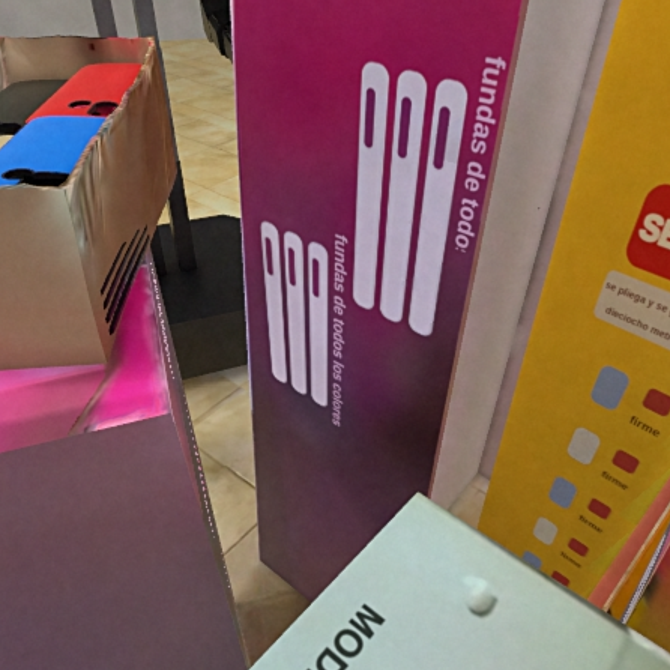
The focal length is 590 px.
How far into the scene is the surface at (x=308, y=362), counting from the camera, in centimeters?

84.3

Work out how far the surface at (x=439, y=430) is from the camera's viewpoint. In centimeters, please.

73.3

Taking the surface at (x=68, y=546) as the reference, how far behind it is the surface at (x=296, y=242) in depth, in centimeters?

29.9

